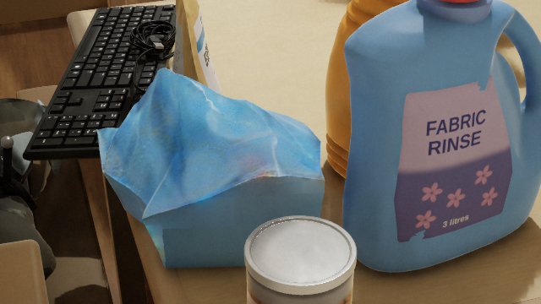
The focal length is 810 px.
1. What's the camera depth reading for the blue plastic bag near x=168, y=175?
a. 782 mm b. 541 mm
a.
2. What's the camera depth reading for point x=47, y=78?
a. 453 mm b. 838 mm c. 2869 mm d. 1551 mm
c.
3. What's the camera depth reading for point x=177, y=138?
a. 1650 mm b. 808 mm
b.
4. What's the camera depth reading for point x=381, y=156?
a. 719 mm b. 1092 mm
a.
